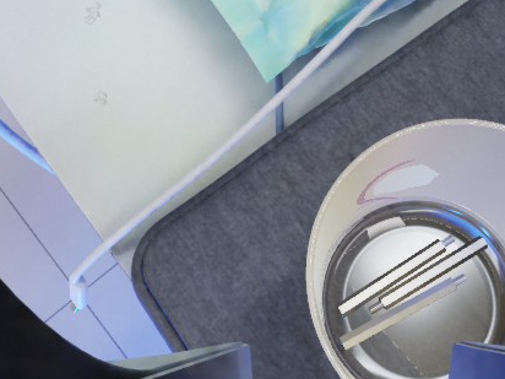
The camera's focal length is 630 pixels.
- the metal spacer located at (406,271) L/R of the gripper: right
- the spot at pixel (103,133) lateral side vs the fingertips: left
- lateral correction for the spot at pixel (191,160): left
- forward reach from the gripper tips to the metal spacer located at (406,271): 9.4 centimetres
- depth reading for the spot at pixel (191,160): 27.4 centimetres
